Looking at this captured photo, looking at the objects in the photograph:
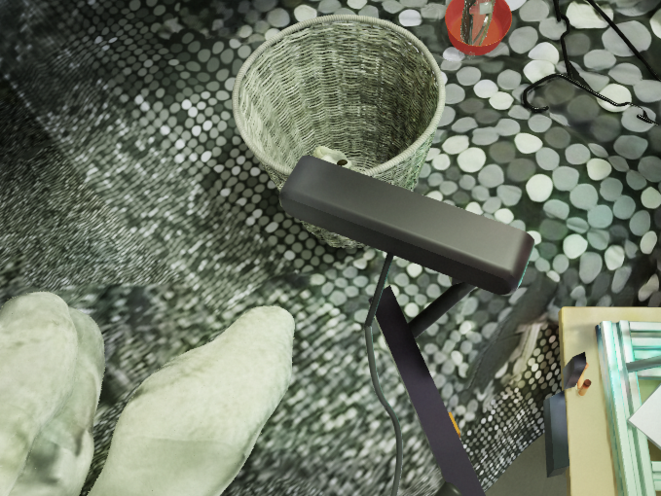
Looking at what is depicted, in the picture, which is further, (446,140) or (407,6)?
(407,6)

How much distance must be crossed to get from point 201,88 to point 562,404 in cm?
82.9

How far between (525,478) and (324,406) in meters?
0.900

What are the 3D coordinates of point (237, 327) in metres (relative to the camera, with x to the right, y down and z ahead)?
(-0.144, 0.124, 0.917)

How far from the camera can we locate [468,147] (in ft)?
3.328

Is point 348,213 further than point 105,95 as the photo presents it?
No

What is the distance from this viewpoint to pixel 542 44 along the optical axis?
3.544 ft

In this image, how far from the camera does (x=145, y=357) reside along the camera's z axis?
98.6cm

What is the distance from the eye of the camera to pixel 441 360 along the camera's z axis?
3.048ft

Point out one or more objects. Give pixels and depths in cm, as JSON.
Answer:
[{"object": "woven wicker basket", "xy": [412, 161], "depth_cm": 77.4}, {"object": "clear plastic packet", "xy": [471, 34], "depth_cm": 108.5}, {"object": "black hanger", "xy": [574, 80], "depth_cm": 104.5}]

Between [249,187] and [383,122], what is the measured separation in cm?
26.7

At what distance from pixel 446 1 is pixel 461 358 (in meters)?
0.697

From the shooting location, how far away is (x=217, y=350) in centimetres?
90.1

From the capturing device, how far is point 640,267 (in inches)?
39.91

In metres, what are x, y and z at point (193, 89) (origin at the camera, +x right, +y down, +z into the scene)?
(-0.253, -0.292, 1.123)

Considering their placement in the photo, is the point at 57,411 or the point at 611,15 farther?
the point at 611,15

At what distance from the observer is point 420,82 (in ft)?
2.750

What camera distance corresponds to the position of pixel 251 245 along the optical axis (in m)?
1.028
